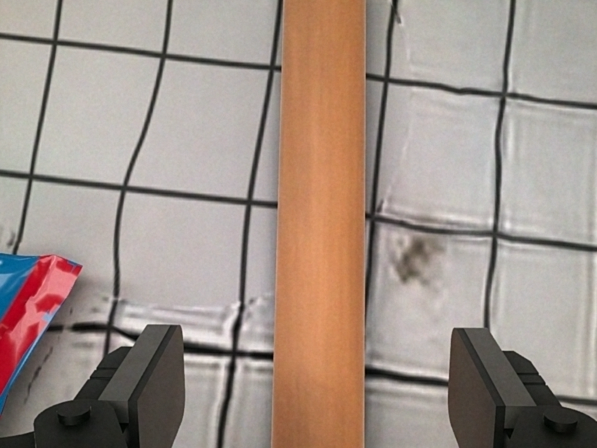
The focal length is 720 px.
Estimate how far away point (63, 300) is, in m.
0.21
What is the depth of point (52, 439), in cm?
10.4
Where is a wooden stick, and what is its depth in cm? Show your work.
Position in the image: (337, 86)
Edge pixels: (277, 223), (364, 224)
Apparent span = sqrt((364 - 277)**2 + (224 - 223)**2) = 87 px
Actual span ~ 2.6 cm
Depth = focal length * actual span / apparent span = 720 * 2.6 / 87 = 21.5 cm
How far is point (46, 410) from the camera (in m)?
0.11
